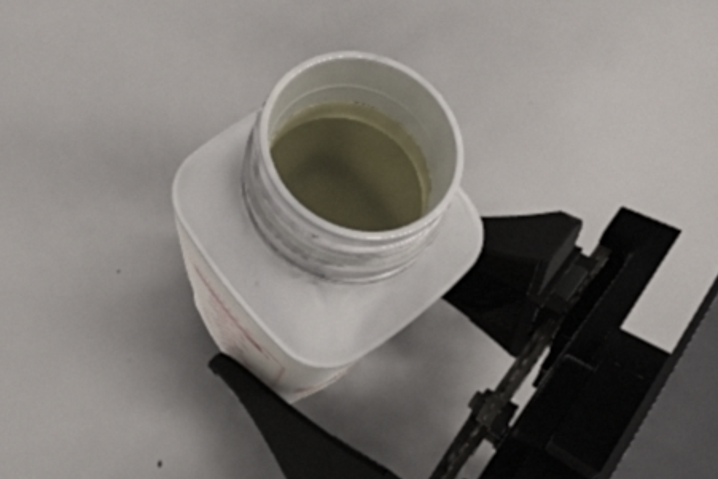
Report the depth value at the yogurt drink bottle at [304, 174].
15.2 cm.
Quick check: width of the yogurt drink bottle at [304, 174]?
5.6 cm.
